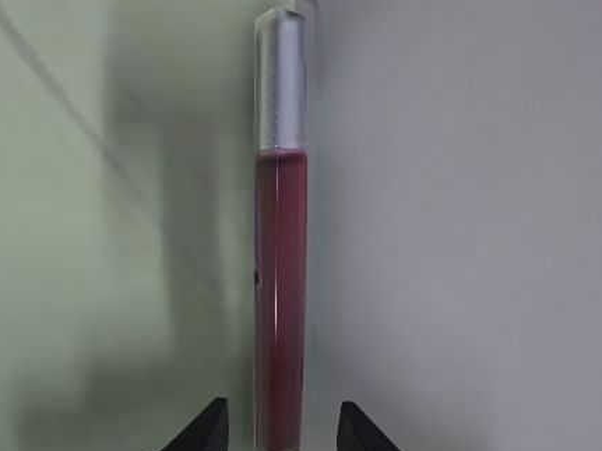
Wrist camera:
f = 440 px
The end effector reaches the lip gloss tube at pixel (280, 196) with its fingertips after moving 0.2 centimetres left, 5.2 centimetres up and 2.6 centimetres forward.
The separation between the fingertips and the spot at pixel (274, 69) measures 9.3 centimetres.
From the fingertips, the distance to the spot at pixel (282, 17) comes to 10.8 centimetres.
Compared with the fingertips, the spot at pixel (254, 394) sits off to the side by 0.9 centimetres left.
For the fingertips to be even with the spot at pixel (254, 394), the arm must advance 1.8 centimetres.
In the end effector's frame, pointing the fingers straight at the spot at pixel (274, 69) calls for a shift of 0.4 centimetres left and 8.6 centimetres up.
